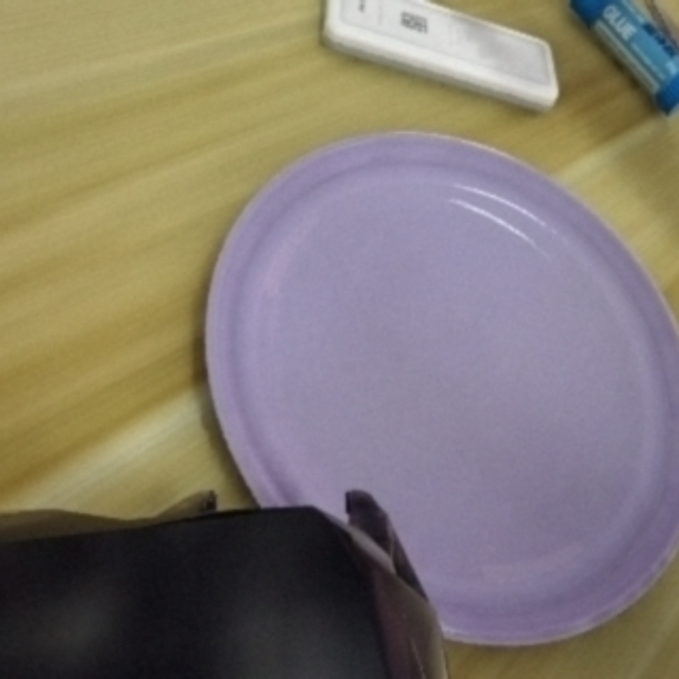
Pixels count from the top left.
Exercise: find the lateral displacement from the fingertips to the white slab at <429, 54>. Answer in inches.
About 2.1 inches right, I think.
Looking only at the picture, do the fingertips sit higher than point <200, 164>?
No.
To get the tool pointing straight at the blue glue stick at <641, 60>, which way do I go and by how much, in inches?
Move 7.5 inches right and 3.9 inches up.
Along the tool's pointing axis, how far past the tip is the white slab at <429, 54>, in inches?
Approx. 8.1 inches.
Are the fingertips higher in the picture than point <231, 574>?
Yes.
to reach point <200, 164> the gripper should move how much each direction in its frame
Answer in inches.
You'd move 1.9 inches left, 2.3 inches up and 5.0 inches forward.
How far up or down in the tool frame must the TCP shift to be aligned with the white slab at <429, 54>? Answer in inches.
For the arm to point straight at the white slab at <429, 54>, its up/down shift in the gripper's frame is 3.9 inches up.
